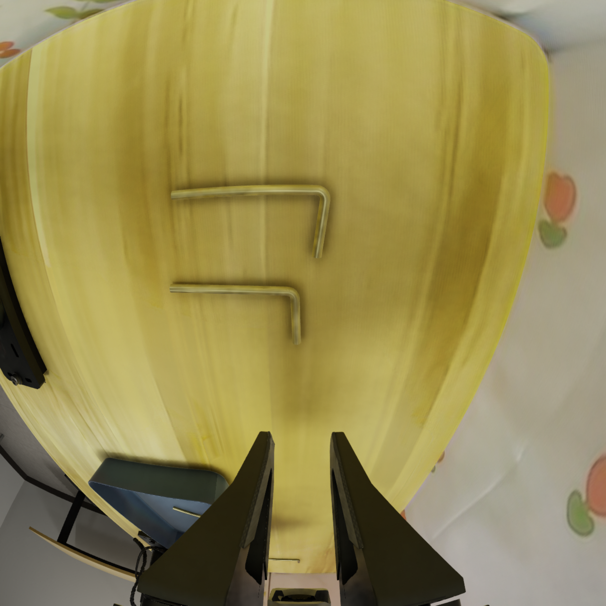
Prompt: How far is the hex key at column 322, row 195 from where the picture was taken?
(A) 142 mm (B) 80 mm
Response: (A) 142 mm

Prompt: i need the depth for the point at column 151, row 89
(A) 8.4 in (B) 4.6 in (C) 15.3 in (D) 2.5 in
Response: (B) 4.6 in

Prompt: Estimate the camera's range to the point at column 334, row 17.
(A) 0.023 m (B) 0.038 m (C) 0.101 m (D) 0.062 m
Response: (C) 0.101 m

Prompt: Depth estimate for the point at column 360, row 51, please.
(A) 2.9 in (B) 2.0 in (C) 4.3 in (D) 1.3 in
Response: (C) 4.3 in

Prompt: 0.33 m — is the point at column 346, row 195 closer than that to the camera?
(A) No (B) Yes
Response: (B) Yes

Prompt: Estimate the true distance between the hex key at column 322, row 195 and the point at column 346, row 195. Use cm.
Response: 1.4 cm.

